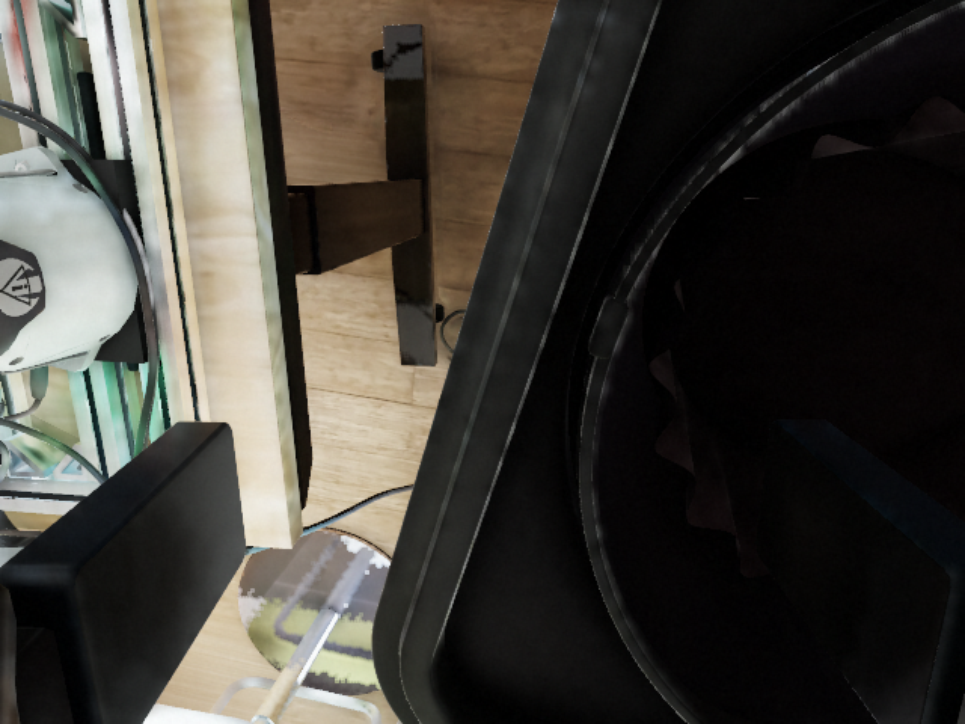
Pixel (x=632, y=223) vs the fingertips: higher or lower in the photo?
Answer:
higher
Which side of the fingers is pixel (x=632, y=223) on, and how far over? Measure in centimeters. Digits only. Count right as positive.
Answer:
+2.2
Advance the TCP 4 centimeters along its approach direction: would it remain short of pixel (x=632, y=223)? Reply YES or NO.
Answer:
NO
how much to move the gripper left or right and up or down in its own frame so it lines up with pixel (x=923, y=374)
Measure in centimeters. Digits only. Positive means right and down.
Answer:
[+12.1, +1.3]
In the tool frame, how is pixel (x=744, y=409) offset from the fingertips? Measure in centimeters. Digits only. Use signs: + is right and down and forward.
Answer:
[+7.5, +2.6, +9.2]
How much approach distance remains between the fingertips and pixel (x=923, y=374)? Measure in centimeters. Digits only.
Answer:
8.4
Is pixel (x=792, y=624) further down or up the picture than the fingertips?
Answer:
down
